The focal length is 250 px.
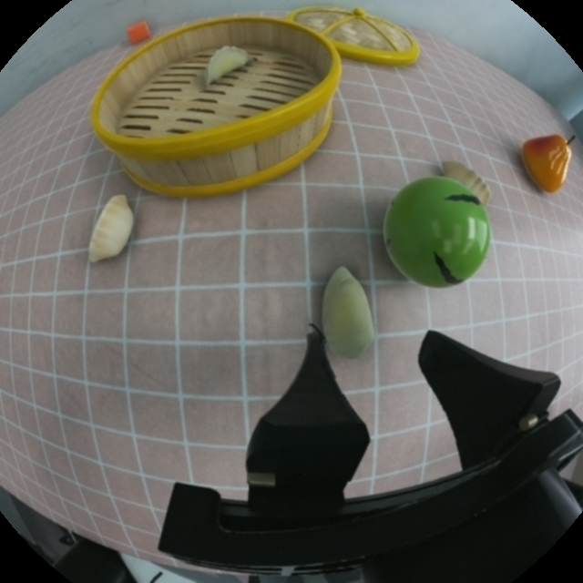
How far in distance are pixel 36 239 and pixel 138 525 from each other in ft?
1.020

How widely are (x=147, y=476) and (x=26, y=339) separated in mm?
187

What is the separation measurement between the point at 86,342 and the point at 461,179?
0.354 meters

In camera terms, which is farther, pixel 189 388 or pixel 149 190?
pixel 149 190

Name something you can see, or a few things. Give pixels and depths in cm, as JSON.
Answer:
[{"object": "pale green dumpling", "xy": [347, 301], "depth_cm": 15.1}, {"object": "white dumpling", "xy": [105, 237], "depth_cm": 15.0}, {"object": "bamboo steamer", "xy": [258, 161], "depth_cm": 15.9}, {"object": "orange pear", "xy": [536, 162], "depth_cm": 18.2}, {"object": "green toy fruit", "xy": [423, 240], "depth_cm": 12.1}]

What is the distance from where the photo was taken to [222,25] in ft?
0.507

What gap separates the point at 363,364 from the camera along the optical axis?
16.8 cm

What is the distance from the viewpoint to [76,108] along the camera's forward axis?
0.648 ft

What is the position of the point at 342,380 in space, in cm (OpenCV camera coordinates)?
(3.5, 6.2, 16.6)

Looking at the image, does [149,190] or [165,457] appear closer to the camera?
[165,457]

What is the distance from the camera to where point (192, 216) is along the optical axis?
0.585 feet

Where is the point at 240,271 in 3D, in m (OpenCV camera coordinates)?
(-0.035, -0.014, 0.173)

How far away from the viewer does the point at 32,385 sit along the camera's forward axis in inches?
5.74

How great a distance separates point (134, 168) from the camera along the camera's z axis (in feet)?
0.490

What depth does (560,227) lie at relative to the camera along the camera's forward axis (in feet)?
0.676

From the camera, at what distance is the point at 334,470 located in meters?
0.044

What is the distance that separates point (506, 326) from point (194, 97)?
1.186 ft

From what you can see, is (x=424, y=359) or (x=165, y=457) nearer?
(x=424, y=359)
